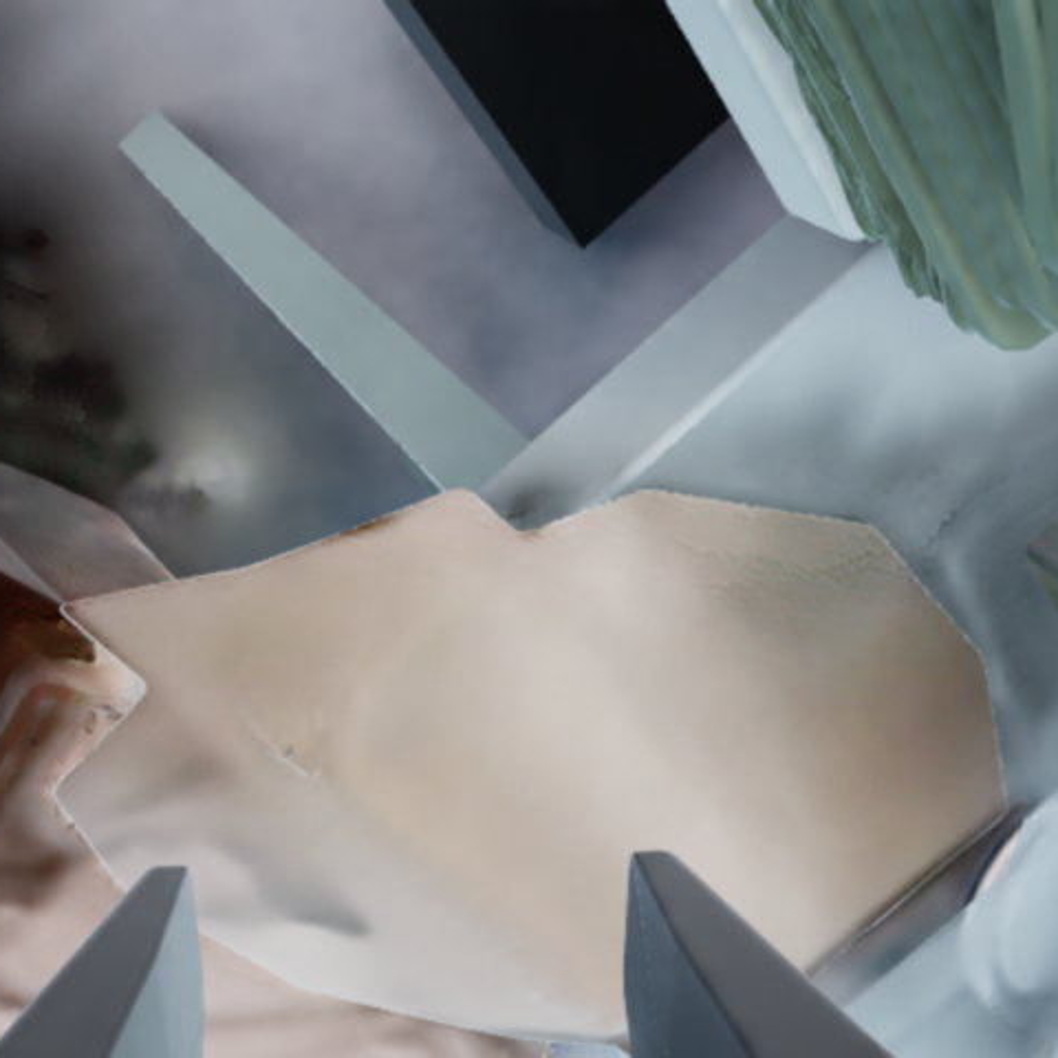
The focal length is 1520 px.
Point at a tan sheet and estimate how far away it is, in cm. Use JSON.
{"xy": [349, 790], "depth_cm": 41.7}
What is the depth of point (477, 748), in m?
0.422
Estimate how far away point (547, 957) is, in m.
0.477
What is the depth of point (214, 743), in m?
0.452
